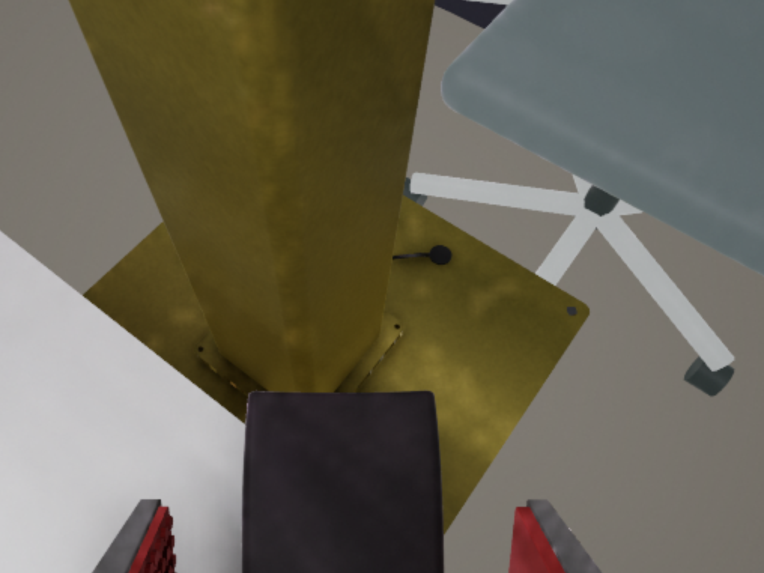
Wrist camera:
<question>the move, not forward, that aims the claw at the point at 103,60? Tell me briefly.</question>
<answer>Translate 4.8 inches left and 5.1 inches up.</answer>
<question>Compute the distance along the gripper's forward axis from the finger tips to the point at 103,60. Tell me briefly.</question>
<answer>I'd say 8.4 inches.</answer>
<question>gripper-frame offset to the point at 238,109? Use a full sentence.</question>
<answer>Move the gripper 1.7 inches left, 4.0 inches up and 5.9 inches forward.</answer>
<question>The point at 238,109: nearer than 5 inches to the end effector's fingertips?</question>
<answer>no</answer>
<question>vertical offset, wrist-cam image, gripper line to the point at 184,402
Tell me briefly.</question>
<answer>Move 0.4 inches up.</answer>
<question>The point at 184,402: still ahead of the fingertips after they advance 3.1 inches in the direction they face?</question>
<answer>no</answer>
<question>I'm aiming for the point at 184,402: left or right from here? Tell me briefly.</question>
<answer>Looks like left.</answer>
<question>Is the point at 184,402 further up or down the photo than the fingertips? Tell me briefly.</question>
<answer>The point at 184,402 is further up in the photo.</answer>
